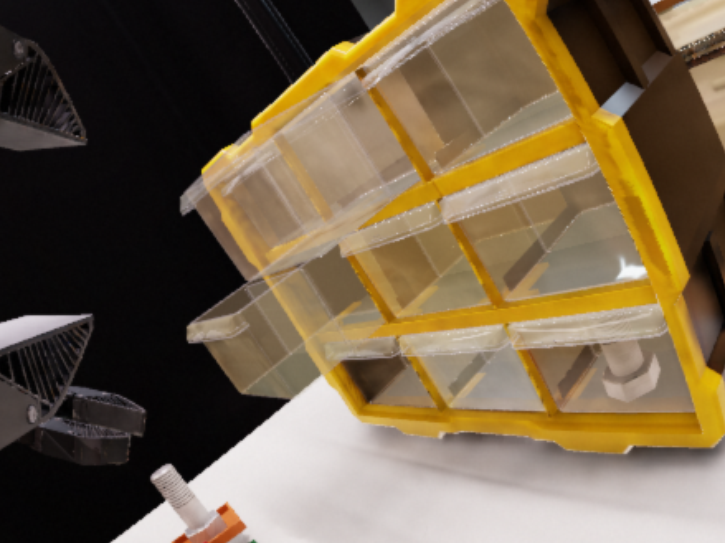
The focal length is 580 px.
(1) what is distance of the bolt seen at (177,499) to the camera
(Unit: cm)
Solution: 46.9 cm from the camera.
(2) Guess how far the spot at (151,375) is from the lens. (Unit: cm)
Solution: The depth is 166.3 cm.
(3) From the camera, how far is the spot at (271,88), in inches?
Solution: I'd estimate 78.9 in.
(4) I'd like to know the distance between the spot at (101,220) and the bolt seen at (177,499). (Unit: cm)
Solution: About 139.0 cm, straight-line.
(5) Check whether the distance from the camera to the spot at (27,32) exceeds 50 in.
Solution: Yes.
